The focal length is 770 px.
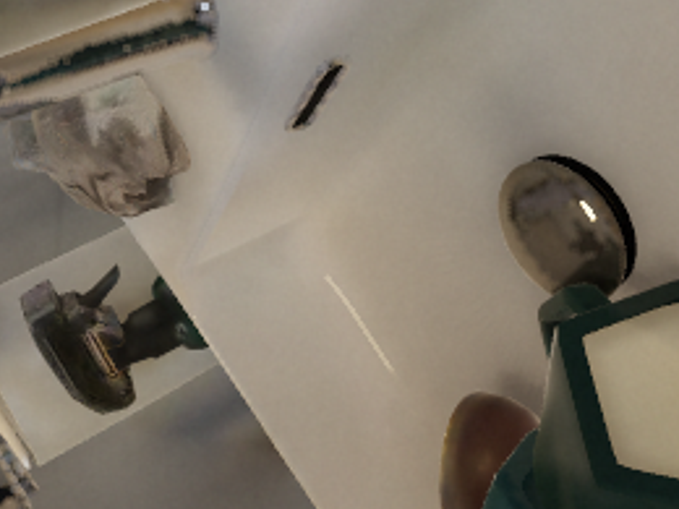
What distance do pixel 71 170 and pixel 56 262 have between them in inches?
10.05

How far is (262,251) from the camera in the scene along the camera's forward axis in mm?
491

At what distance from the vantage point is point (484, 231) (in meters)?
0.368

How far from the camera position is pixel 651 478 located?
0.731 ft

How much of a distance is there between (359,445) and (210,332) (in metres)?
0.115

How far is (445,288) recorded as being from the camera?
417mm

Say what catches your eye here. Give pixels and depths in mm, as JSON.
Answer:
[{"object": "chrome drain stopper", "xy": [539, 228], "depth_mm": 308}, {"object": "dark green mug", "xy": [669, 411], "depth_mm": 242}]

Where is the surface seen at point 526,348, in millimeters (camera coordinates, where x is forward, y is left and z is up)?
(385, -96, -48)

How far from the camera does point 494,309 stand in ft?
1.281

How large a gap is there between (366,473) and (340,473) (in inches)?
0.65

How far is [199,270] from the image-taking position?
0.475 meters

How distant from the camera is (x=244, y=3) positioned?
0.258 metres

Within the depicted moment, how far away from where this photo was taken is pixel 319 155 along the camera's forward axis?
1.230 feet

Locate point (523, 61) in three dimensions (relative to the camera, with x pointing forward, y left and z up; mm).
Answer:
(287, -71, 74)
